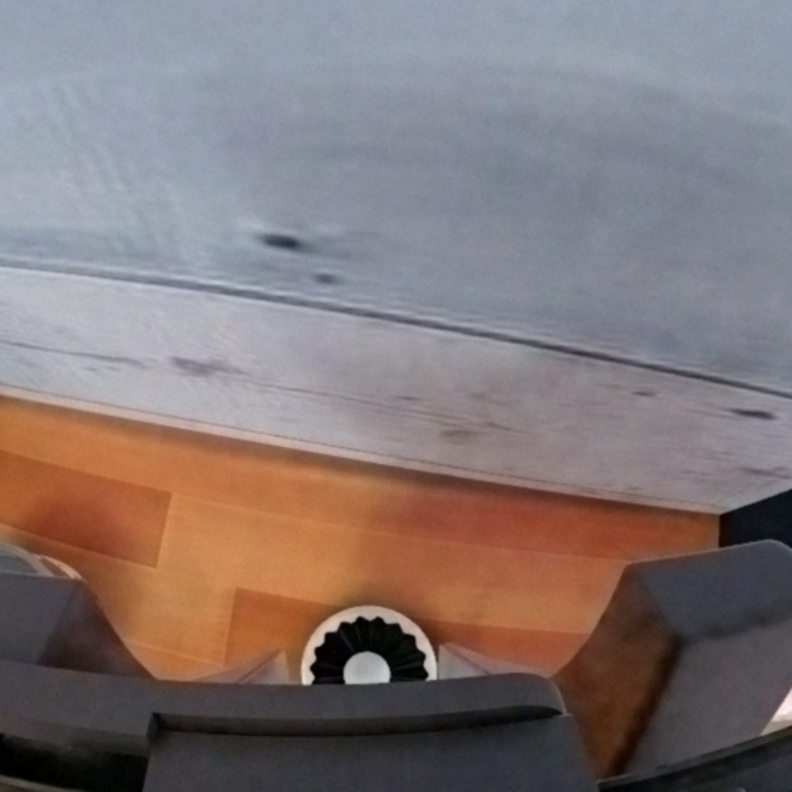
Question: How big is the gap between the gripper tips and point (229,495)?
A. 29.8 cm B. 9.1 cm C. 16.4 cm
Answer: B. 9.1 cm

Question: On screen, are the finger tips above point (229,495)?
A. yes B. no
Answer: B. no

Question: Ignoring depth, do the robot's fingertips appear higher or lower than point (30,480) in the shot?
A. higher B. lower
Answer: B. lower

